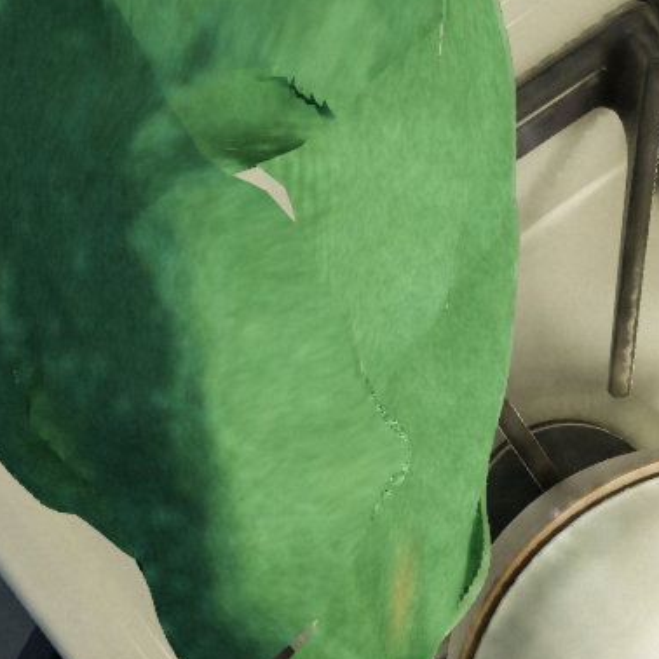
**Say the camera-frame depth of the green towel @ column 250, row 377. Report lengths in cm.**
15

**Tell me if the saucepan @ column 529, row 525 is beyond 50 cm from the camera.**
nope

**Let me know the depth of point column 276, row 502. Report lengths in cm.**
15

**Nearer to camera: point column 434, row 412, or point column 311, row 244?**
point column 311, row 244

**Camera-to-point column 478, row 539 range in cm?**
26

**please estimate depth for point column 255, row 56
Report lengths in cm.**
17

